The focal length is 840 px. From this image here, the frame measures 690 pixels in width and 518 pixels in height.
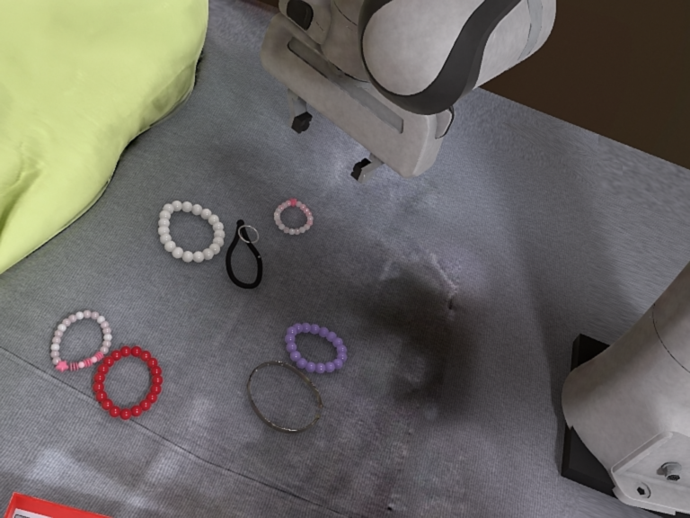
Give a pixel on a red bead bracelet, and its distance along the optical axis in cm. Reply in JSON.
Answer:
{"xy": [109, 361], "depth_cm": 71.6}

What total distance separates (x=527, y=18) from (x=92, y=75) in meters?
0.493

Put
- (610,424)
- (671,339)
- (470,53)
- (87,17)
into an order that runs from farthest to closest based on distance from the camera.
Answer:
(87,17) > (610,424) > (671,339) > (470,53)

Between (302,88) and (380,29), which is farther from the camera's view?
(302,88)

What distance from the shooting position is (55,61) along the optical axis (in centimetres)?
88.5

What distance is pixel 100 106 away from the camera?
2.912 ft

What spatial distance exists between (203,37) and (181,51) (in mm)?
58

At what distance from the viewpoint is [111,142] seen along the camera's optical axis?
880 millimetres

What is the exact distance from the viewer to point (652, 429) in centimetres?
73.1

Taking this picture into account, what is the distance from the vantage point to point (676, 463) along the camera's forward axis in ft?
2.470

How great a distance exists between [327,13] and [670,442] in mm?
476

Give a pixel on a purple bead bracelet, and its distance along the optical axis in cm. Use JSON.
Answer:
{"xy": [289, 346], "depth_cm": 77.7}

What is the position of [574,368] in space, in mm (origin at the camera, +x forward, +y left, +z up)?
(860, -235, -112)

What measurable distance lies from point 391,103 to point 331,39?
7.7 centimetres

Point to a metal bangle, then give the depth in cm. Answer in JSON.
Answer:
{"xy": [260, 415], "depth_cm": 72.4}

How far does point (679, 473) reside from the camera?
2.461 feet

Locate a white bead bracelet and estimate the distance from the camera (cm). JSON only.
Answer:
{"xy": [204, 254], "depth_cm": 82.6}

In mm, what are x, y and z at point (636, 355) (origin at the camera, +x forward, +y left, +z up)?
(740, -257, -85)

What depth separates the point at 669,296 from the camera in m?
0.712

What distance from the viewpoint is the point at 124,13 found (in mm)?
954

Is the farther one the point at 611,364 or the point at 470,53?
the point at 611,364

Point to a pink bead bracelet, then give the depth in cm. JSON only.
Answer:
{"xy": [292, 231], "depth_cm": 88.4}
